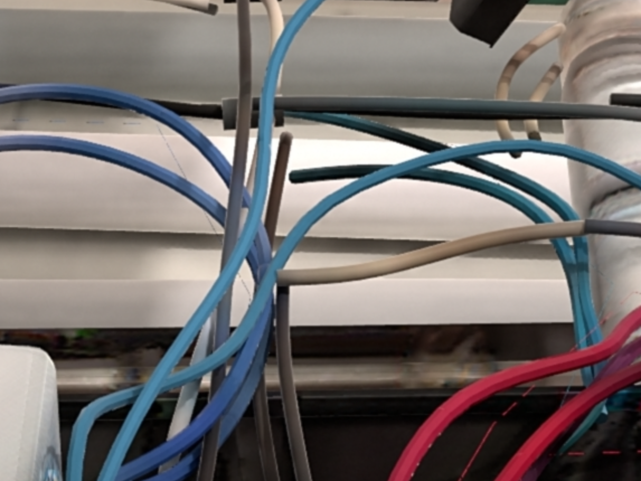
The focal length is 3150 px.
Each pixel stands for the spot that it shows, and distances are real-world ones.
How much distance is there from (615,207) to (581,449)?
72 millimetres

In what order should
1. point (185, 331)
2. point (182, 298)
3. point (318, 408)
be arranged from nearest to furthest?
point (185, 331) → point (318, 408) → point (182, 298)

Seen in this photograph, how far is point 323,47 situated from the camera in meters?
0.87

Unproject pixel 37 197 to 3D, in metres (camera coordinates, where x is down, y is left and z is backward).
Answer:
(-0.011, 0.074, -0.825)

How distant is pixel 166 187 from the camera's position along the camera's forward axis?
2.695 ft

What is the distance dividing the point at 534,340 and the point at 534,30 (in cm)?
27.5

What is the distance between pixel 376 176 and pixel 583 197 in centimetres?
6.1

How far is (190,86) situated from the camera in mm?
873

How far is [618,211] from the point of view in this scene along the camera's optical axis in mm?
490

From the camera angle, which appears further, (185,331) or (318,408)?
(318,408)

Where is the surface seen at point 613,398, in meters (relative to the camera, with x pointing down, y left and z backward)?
(0.022, -0.040, -0.434)

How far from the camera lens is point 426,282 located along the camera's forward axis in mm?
776

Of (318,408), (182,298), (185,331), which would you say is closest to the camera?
(185,331)

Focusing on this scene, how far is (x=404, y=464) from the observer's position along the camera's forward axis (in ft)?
1.30

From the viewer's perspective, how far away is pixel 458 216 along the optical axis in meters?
0.82

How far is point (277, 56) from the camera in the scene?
0.44m

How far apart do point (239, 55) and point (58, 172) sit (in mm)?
355

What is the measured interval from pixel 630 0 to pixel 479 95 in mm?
330

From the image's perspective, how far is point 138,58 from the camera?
0.87 metres

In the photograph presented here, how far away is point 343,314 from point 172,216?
0.244 feet

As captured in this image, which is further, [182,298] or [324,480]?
[182,298]

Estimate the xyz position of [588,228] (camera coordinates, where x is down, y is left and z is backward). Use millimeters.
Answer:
(-2, -38, -448)
